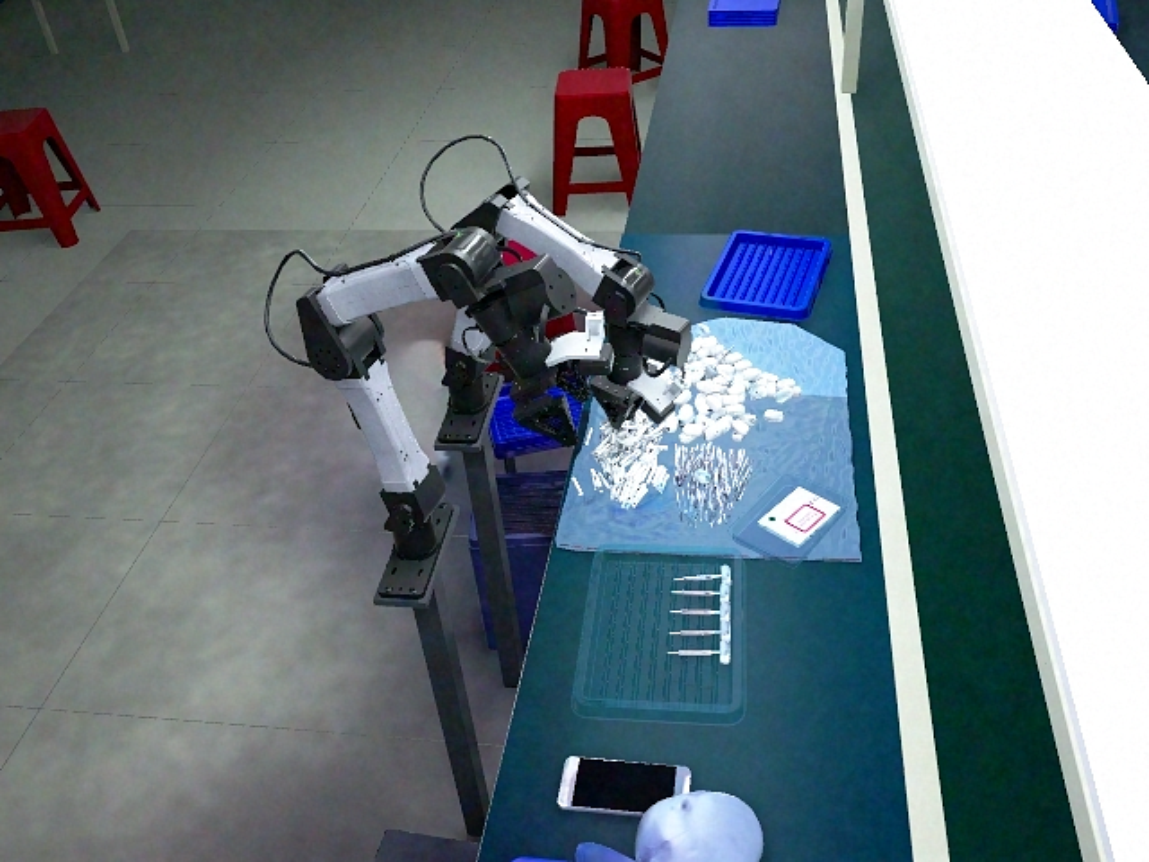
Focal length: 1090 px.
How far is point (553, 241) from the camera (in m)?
1.593
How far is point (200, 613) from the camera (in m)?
2.635
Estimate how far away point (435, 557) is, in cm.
163.3
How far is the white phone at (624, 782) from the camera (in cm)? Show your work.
True size ≈ 6.9 cm
Edges: (622, 815), (627, 761)
Apparent size = √((627 - 622)² + (815 - 761)²) = 54 px
Distance from the camera = focal length × true size / apparent size = 1090 × 6.9 / 54 = 139.3 cm
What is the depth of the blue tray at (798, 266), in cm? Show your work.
True size ≈ 21.6 cm
Edges: (714, 268), (821, 280)
Apparent size = √((821 - 714)² + (280 - 268)²) = 108 px
Distance from the camera = focal length × true size / apparent size = 1090 × 21.6 / 108 = 218.0 cm
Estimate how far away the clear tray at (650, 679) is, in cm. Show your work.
True size ≈ 21.9 cm
Edges: (581, 631), (744, 636)
Apparent size = √((744 - 581)² + (636 - 631)²) = 163 px
Distance from the camera = focal length × true size / apparent size = 1090 × 21.9 / 163 = 146.4 cm
